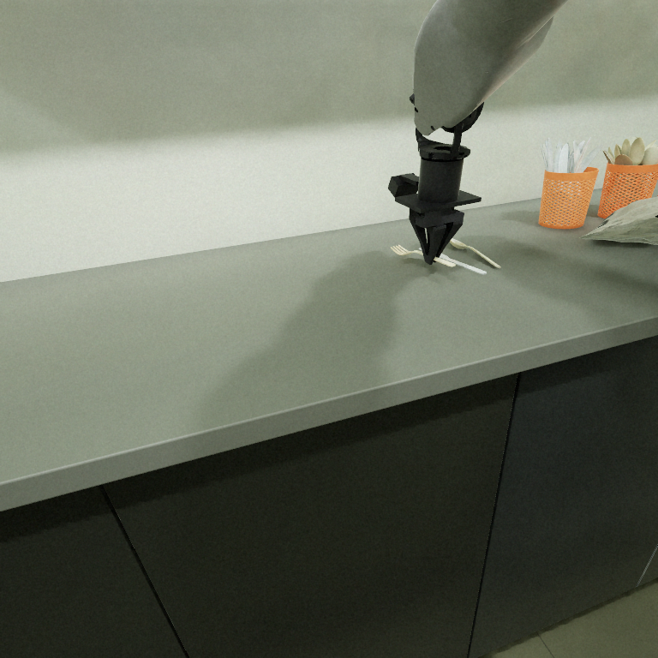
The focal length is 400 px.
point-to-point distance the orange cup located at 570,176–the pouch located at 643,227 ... 20.4cm
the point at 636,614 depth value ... 94.0cm
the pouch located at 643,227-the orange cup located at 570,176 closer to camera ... The pouch
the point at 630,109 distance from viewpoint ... 102.5cm
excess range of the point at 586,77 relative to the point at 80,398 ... 54.2cm
